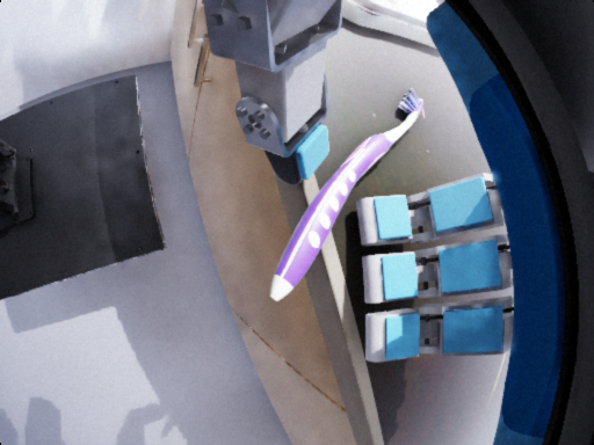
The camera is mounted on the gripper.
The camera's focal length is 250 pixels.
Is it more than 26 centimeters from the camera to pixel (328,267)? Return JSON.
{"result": false}
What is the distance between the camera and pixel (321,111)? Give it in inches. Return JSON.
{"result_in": 4.2}
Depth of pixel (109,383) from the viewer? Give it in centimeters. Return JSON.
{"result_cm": 68.7}
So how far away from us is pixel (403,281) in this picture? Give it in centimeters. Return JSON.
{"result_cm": 11.6}
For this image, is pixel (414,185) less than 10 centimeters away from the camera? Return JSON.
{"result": false}
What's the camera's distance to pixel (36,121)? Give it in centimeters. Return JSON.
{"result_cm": 40.3}
